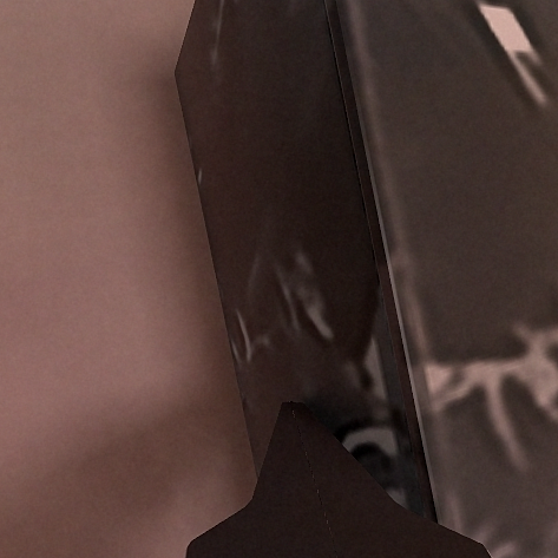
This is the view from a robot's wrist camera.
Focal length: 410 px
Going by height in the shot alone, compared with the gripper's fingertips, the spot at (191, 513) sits lower.
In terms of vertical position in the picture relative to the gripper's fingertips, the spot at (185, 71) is further up.
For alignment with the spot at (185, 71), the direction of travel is left.
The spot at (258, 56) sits 5.4 centimeters from the gripper's fingertips.
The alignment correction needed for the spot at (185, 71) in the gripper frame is 2.0 centimeters to the left and 5.7 centimeters up.
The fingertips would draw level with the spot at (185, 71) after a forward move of 3.9 centimeters.
